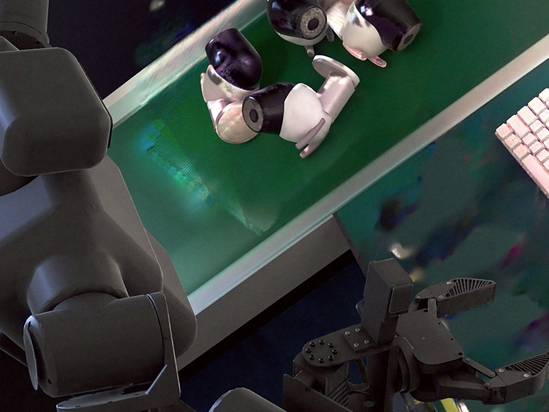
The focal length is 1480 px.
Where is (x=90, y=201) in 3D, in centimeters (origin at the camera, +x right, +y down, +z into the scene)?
(-19.3, -0.5, 155.5)

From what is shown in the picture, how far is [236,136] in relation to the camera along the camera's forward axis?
232.8cm

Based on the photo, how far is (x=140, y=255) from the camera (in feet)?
5.284

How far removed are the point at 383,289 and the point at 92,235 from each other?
341 millimetres

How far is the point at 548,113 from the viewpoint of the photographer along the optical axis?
6.577 feet

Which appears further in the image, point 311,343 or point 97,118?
point 97,118

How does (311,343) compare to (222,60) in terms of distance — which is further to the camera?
(222,60)

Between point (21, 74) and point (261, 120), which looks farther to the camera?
point (261, 120)

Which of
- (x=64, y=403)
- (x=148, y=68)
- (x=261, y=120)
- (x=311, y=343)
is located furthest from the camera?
(x=148, y=68)

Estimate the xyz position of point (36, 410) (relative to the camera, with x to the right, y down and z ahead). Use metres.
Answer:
(-0.282, 0.243, 1.755)

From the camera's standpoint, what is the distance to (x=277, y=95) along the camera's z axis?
7.273ft

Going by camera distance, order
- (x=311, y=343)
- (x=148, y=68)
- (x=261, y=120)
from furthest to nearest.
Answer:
(x=148, y=68) → (x=261, y=120) → (x=311, y=343)

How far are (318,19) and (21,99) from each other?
875mm

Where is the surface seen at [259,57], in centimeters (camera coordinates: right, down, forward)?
(-2.4, -23.5, 234.5)

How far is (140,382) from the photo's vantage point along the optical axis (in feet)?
5.077

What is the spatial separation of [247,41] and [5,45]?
2.168 feet

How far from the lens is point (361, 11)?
2226 mm

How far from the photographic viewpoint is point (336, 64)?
2.221 metres

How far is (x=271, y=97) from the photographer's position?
2.214m

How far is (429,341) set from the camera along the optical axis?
1444 mm

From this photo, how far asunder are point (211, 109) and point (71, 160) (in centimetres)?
84.6

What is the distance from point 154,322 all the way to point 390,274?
0.843ft

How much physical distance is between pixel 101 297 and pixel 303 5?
89.9 cm
